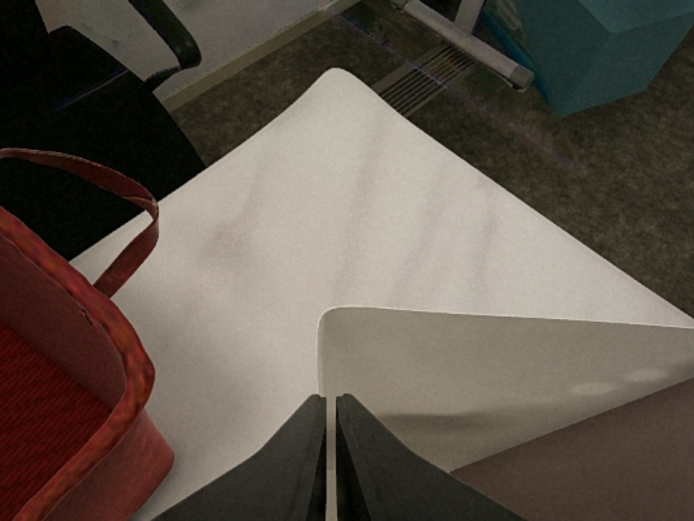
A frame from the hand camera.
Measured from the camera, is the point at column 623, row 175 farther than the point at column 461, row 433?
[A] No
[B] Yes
[B] Yes
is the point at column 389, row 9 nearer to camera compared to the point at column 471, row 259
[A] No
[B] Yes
[A] No
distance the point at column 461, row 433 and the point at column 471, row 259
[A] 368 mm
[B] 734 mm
[A] 368 mm
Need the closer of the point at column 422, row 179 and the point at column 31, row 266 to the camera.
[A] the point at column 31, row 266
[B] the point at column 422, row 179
[A] the point at column 31, row 266
